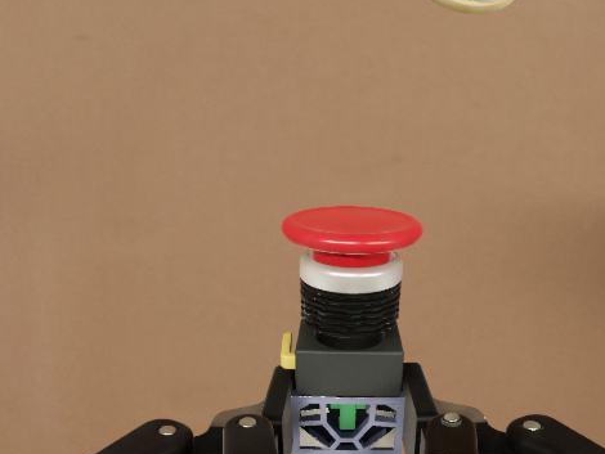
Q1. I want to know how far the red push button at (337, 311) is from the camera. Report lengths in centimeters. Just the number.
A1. 13.5

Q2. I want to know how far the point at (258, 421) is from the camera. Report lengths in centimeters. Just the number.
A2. 11.4

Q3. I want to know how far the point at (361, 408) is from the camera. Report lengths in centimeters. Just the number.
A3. 14.5

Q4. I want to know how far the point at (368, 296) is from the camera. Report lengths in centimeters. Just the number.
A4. 13.2

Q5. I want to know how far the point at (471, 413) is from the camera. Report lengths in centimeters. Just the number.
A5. 12.2

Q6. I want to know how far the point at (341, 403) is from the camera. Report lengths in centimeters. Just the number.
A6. 14.3

